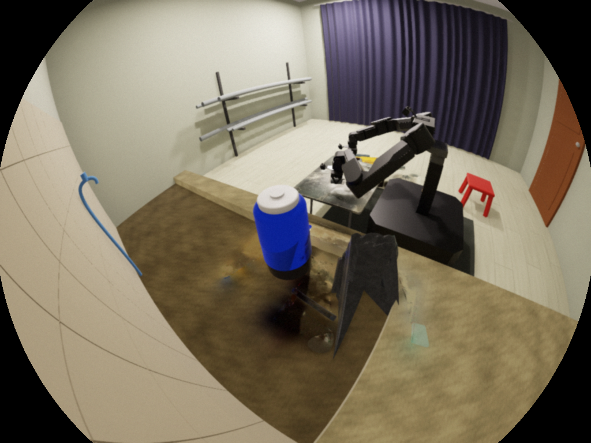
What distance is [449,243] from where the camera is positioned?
0.92 metres

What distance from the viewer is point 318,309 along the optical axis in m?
0.88

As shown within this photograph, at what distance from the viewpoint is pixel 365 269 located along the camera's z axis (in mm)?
871

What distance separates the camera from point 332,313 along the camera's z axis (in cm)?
85.7

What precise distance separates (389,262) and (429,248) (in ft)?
1.06

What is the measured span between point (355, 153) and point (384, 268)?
2.983 ft

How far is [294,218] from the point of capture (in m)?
0.80

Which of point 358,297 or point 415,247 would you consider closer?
point 358,297

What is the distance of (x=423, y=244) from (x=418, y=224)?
0.15 m

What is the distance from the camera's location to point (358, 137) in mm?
1322

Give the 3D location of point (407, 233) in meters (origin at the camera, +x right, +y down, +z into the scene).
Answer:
(0.613, 0.065, 1.023)

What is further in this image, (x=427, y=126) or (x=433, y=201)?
(x=433, y=201)

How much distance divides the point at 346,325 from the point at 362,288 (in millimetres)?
215

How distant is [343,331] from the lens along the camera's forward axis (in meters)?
0.80

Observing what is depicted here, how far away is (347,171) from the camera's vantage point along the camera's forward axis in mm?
911

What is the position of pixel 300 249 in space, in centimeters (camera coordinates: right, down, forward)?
(2.2, 12.5, 92.1)

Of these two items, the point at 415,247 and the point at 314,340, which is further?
the point at 415,247
